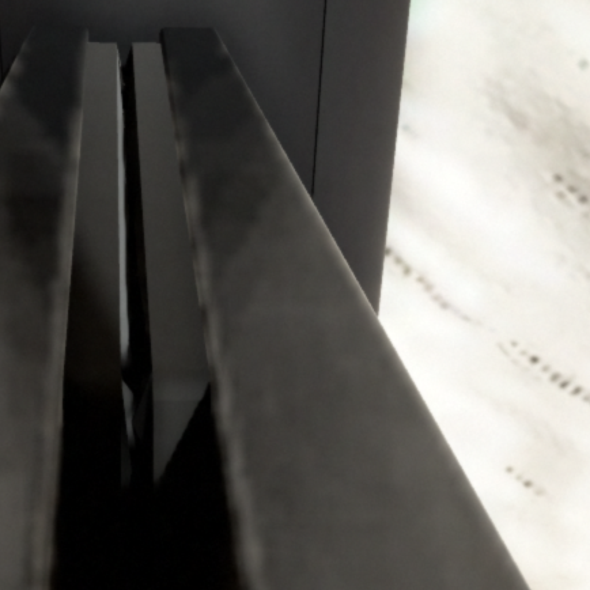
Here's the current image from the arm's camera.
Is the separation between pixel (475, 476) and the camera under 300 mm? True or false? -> true
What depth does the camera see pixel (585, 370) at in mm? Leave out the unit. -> 126
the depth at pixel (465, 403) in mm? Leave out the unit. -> 128
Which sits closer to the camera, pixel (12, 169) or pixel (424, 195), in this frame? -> pixel (12, 169)
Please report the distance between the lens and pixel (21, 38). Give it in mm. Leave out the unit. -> 78
